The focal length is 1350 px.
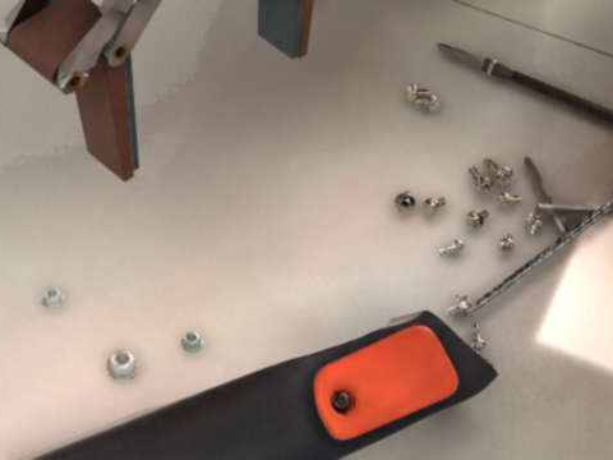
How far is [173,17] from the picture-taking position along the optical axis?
999 mm

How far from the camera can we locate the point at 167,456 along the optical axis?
69.0cm

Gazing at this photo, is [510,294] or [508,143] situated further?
[508,143]

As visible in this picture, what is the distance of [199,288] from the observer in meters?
0.834

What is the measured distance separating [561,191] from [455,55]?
0.462 ft

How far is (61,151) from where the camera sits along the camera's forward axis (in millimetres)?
900

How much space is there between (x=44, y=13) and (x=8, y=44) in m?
0.015

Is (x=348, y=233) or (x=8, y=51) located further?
(x=8, y=51)

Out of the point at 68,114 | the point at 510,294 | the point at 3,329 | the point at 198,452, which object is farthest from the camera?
the point at 68,114

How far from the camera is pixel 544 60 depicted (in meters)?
1.002

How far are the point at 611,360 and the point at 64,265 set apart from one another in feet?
1.121

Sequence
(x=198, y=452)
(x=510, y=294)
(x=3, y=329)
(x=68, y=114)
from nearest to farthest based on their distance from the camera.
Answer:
(x=198, y=452) < (x=3, y=329) < (x=510, y=294) < (x=68, y=114)

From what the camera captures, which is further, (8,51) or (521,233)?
(8,51)

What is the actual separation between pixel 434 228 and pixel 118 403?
0.244m

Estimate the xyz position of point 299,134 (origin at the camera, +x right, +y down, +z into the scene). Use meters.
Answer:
(-0.005, -0.066, 0.929)

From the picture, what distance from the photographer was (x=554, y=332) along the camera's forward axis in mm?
835

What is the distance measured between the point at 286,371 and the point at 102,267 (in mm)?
174

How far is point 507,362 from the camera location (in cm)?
81.7

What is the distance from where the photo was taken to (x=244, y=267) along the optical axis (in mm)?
848

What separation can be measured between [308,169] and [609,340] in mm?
228

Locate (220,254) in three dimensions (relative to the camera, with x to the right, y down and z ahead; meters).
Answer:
(-0.055, 0.016, 0.853)

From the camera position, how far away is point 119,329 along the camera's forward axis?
80.8cm

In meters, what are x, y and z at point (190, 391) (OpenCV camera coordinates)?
(-0.067, 0.094, 0.783)
